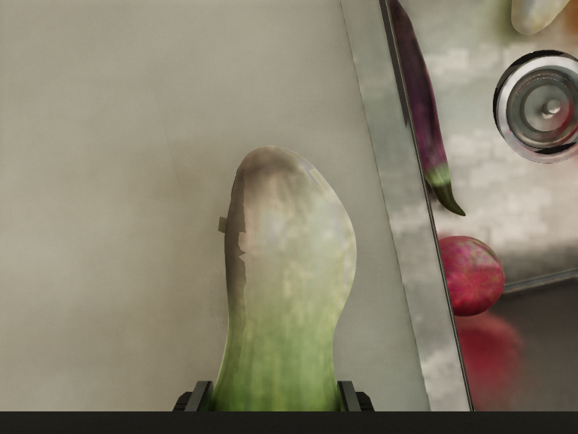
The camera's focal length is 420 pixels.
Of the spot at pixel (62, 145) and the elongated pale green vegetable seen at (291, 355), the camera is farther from the spot at pixel (62, 145).
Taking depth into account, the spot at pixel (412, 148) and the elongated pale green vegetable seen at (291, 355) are 0.138 m apart.
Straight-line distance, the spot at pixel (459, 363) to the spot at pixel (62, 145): 0.269 m.
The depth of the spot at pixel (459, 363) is 0.256 m.
